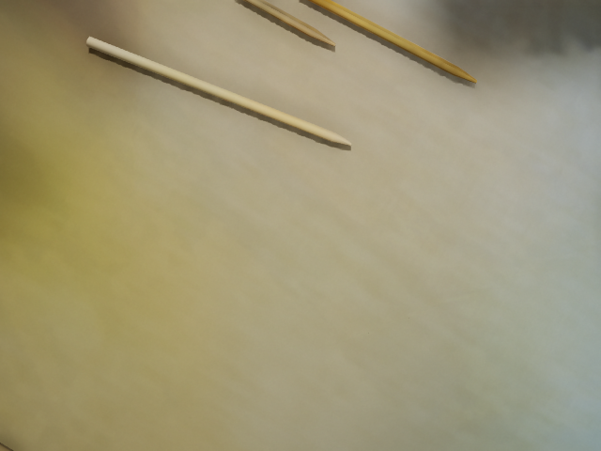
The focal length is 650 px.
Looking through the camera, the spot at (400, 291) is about 10 inches away.
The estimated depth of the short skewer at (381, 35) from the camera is 10 inches.
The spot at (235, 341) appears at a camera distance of 10 inches.
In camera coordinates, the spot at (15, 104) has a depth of 10 inches.
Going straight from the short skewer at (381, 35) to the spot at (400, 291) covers 4 inches.
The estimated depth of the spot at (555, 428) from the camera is 11 inches.
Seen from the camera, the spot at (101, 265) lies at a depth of 10 inches.
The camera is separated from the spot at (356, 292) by 10 inches.
